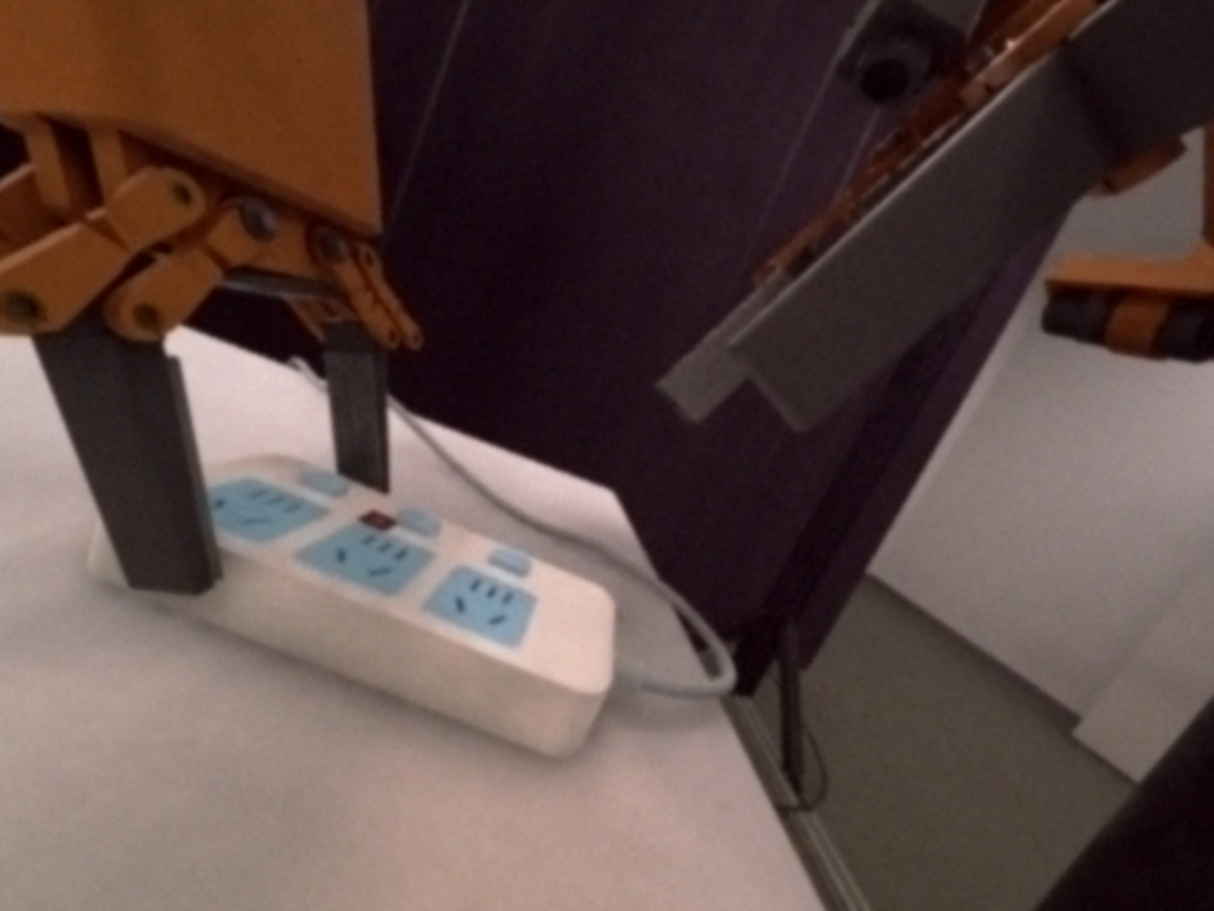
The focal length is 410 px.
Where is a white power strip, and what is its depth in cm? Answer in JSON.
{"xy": [496, 666], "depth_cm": 12.4}
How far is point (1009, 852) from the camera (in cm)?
120.1
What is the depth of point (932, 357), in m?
1.12
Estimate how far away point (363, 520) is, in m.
0.16
